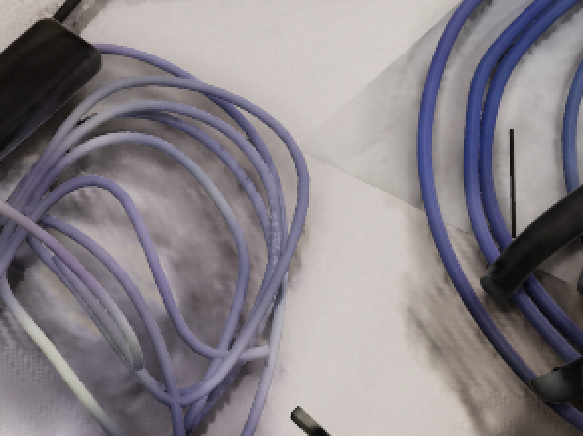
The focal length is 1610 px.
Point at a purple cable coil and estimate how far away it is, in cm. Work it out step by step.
Pixel: (30, 209)
Endpoints: (61, 375), (277, 120)
Apparent size = √((277 − 61)² + (375 − 120)²) = 334 px
Real size ≈ 10.9 cm
Depth = focal length × real size ÷ apparent size = 1610 × 10.9 ÷ 334 = 52.5 cm
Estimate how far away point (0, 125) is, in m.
0.51
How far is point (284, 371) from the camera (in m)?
0.51
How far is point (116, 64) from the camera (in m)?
0.54
